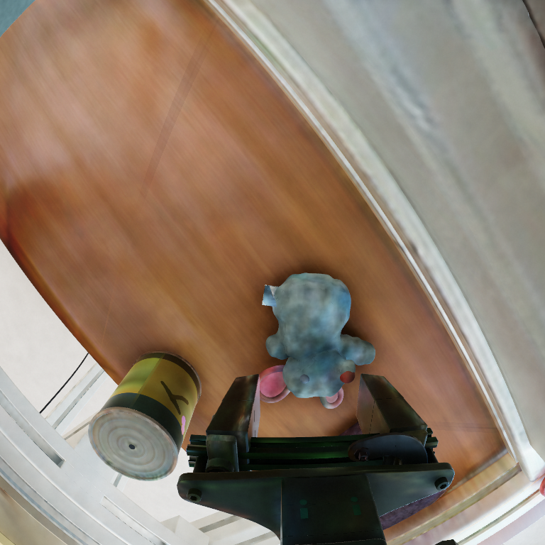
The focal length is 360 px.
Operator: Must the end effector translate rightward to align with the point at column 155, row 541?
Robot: No
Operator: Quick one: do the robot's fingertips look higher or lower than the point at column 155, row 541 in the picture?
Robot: Higher
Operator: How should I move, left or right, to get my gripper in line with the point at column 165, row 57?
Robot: Left
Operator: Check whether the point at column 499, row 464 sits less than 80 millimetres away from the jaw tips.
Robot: No
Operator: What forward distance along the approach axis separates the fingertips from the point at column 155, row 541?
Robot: 0.8 centimetres
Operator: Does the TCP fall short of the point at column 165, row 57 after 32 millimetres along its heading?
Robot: No
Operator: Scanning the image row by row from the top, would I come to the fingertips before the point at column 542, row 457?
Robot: Yes
